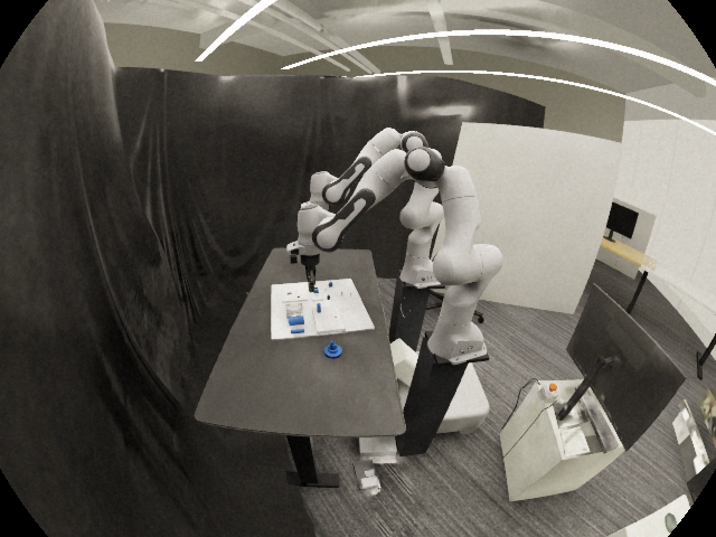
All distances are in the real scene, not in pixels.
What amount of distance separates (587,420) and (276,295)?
151.8 centimetres

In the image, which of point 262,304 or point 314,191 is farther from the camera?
point 314,191

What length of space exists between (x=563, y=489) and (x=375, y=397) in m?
1.252

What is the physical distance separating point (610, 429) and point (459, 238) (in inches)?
44.61

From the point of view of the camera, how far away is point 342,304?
3.846ft

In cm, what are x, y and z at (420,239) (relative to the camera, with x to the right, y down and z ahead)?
(28.2, -13.0, 126.0)

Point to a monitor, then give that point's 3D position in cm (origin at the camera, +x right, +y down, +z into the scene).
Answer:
(606,344), at (94.9, 28.8, 75.4)

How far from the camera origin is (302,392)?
765 mm

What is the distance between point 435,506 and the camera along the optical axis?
97.0 centimetres

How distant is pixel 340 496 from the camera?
1.027 metres

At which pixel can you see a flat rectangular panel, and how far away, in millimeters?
[571, 445], 731 millimeters

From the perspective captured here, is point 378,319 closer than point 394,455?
Yes

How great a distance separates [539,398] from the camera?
100.5 centimetres

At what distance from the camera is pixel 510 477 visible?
100.5cm

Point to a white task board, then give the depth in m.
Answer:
(285,305), 1.139 m

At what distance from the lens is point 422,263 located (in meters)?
1.304

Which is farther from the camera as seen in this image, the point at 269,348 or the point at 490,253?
the point at 269,348

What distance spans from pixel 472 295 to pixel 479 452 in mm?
1064

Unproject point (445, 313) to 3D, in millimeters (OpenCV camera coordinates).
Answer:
(280, 144, 862)

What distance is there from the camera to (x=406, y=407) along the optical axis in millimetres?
1186
